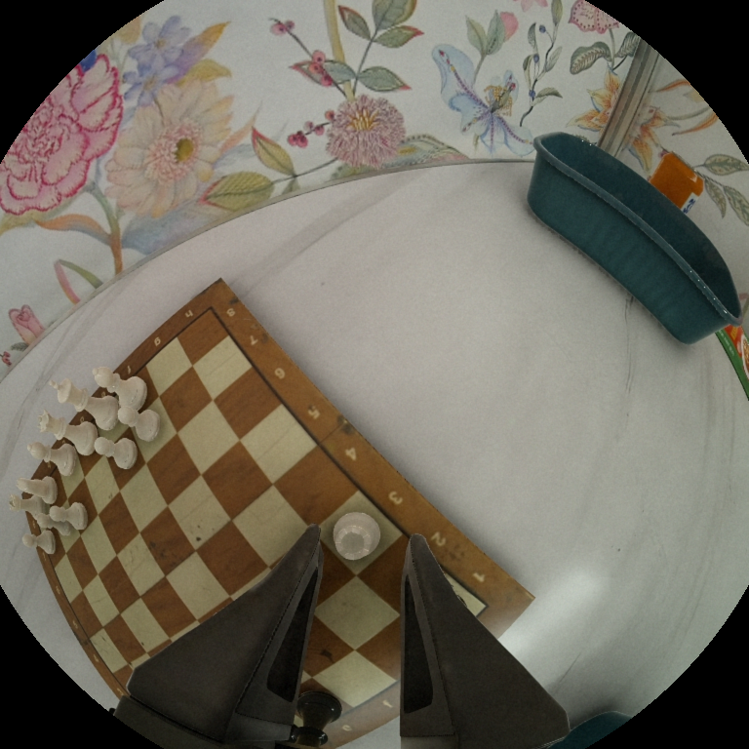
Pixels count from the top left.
How far are the pincers' tips from the spot at (251, 379)?
8.7cm
Which is nearer the gripper, the spot at (266, 528) or the spot at (161, 445)?
The spot at (266, 528)
